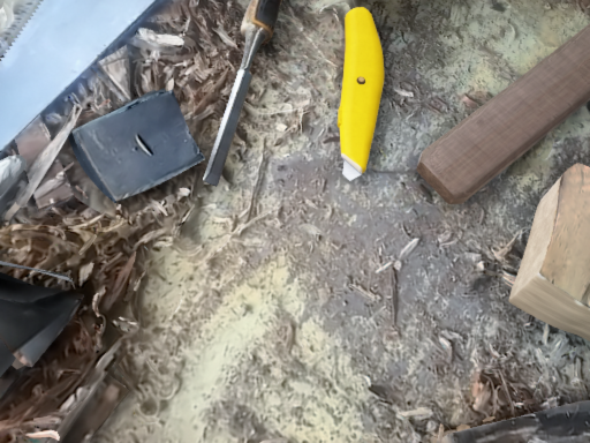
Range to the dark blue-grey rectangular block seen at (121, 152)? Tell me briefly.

Depth: 57 cm.

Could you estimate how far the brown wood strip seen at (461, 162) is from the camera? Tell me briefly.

Somewhere near 61 cm.

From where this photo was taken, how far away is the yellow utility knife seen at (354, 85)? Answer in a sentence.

It's roughly 62 cm from the lens.

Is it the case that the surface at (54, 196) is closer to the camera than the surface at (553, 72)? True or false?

true

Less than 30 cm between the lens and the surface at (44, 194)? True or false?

false

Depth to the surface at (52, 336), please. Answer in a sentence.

It's roughly 49 cm from the lens.

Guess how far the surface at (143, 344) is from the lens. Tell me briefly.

Roughly 54 cm from the viewpoint.

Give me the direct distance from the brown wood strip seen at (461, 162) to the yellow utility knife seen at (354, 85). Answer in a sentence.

It's about 10 cm.

